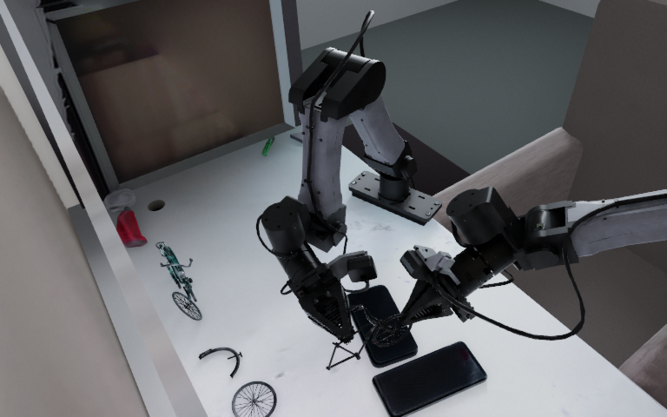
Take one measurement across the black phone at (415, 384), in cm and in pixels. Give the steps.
Real size: about 16.7 cm
Endpoints: (380, 400), (475, 358)
Apparent size = sqrt((475 - 380)^2 + (400 - 358)^2) = 104 px
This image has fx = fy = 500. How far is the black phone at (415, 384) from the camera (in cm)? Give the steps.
Depth = focal length * real size / apparent size = 500 * 16.7 / 104 = 80.3 cm
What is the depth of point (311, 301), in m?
0.745
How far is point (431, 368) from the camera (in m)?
0.784
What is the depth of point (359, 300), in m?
0.887
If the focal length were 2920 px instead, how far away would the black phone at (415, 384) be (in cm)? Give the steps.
Depth = focal length * real size / apparent size = 2920 * 16.7 / 104 = 468.9 cm
